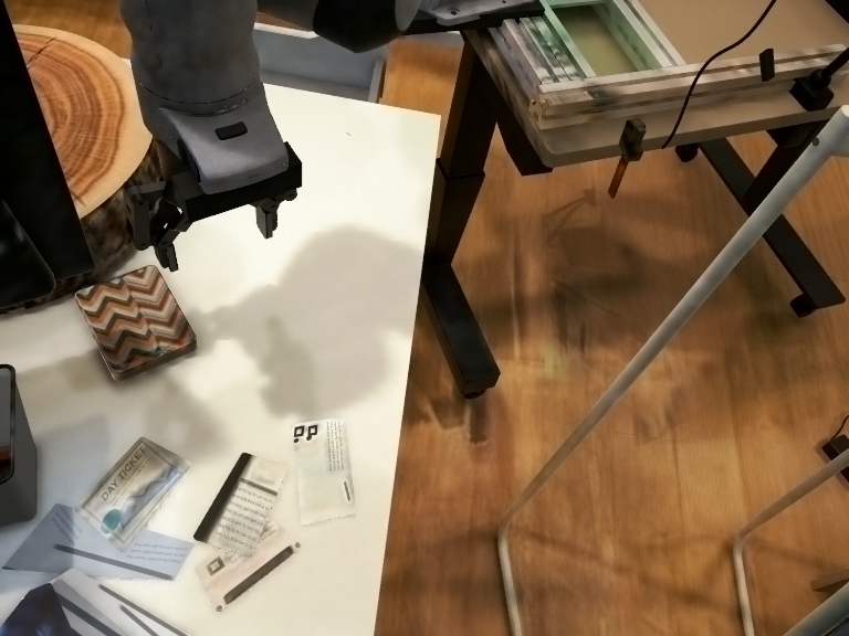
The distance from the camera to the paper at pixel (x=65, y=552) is 613 millimeters.
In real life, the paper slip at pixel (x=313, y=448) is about 93 millimeters long.
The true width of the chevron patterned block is 80 millimeters.
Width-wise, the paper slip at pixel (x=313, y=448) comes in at 47 millimeters.
